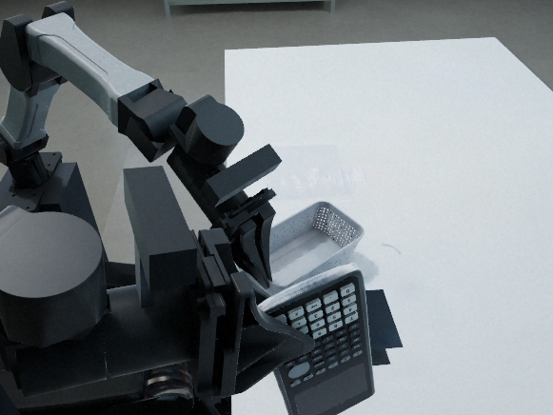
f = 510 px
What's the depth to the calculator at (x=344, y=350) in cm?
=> 43.9 cm
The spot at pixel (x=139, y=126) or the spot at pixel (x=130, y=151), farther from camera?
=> the spot at pixel (x=130, y=151)
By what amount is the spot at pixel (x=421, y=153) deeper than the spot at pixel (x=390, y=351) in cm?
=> 35.0 cm
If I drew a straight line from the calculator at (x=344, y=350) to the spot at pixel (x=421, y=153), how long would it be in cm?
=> 67.4 cm
